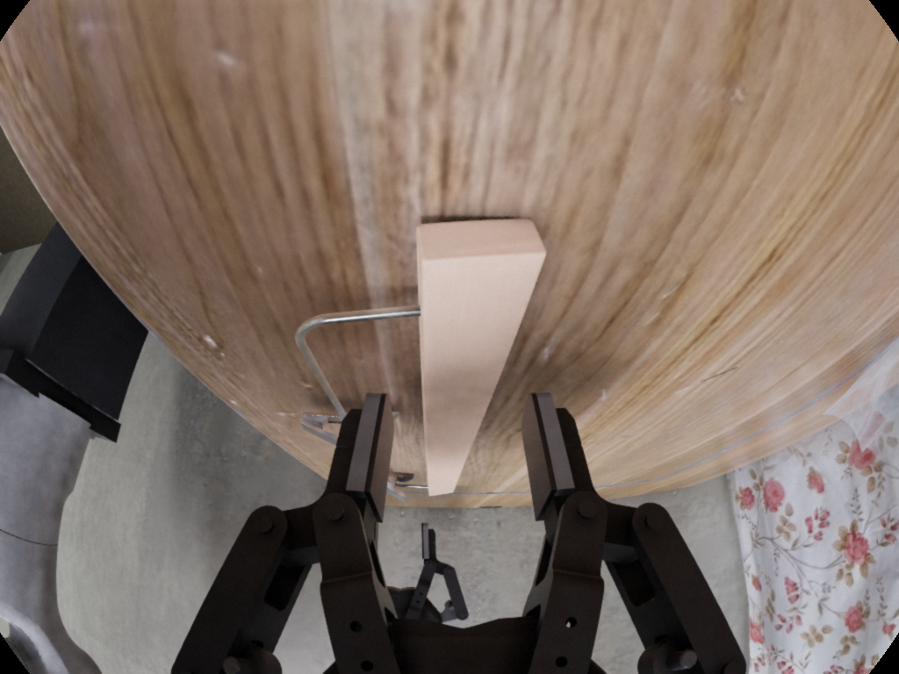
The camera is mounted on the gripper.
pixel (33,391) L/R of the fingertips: left
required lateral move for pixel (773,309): right
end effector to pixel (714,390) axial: 42 millimeters
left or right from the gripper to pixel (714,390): right
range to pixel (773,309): 109 millimeters
